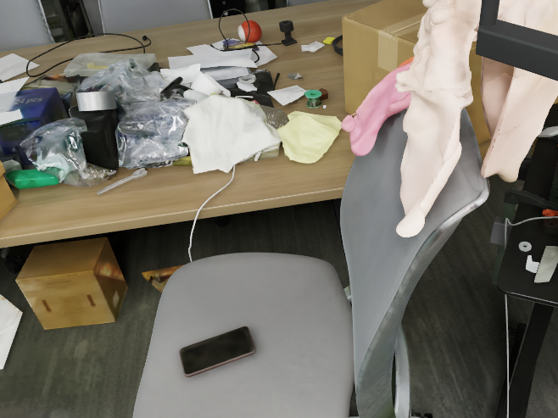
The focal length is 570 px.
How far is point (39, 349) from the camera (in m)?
1.99
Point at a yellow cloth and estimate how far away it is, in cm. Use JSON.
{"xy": [308, 139], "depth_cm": 144.0}
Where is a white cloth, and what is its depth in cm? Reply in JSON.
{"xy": [238, 131], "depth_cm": 142.8}
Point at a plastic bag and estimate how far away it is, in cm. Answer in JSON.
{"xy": [52, 153], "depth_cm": 139.6}
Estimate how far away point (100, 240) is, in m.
1.99
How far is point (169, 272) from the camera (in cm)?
216.4
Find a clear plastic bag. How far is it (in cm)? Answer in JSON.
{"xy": [159, 129], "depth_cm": 145.1}
